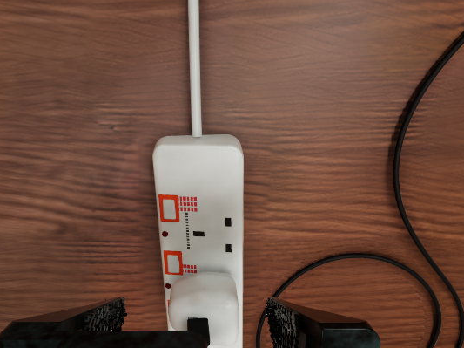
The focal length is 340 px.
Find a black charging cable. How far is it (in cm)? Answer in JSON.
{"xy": [455, 47], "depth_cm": 23.2}
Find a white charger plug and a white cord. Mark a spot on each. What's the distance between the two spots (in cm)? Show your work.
White charger plug: pixel (211, 296), depth: about 23.4 cm
White cord: pixel (194, 105), depth: about 23.8 cm
Gap in the image plane: about 13.2 cm
Depth gap = 23.8 - 23.4 = 0.4 cm
Total distance = sqrt(gap in the image plane^2 + depth gap^2) = sqrt(13.2^2 + 0.4^2) = 13.2 cm
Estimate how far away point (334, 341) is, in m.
0.116
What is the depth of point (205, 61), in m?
0.240
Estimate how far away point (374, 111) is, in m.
0.253
